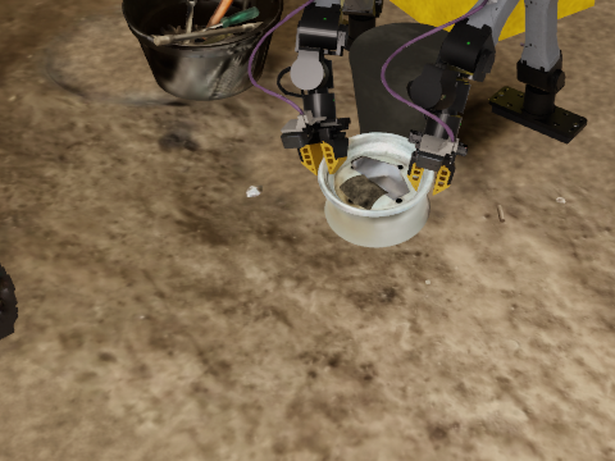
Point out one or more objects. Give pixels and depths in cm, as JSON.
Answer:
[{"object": "green screwdriver", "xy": [245, 14], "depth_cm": 227.4}, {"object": "dark grey sandpaper sheet", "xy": [358, 187], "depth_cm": 180.7}]

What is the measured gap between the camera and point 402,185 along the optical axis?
1.814m

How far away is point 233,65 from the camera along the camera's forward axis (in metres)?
2.151

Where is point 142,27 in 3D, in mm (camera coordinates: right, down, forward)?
(-363, -447, 2265)

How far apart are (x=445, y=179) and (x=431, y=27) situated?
0.373 metres

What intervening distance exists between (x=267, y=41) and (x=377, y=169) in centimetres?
50.5

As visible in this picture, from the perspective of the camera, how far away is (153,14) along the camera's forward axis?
2301 mm

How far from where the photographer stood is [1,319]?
68.64 inches

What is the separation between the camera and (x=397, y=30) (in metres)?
1.975

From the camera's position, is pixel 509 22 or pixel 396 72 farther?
pixel 509 22

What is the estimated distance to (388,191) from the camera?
1.807 meters

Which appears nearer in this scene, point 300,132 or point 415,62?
point 300,132

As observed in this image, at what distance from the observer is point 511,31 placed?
7.783 ft

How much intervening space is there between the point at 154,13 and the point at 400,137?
75.3cm

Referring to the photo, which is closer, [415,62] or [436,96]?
[436,96]

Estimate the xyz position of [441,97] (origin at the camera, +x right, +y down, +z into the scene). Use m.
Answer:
(0.216, -0.214, 1.657)

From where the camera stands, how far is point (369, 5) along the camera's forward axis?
219.3 centimetres

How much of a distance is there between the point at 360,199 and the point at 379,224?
0.058 metres
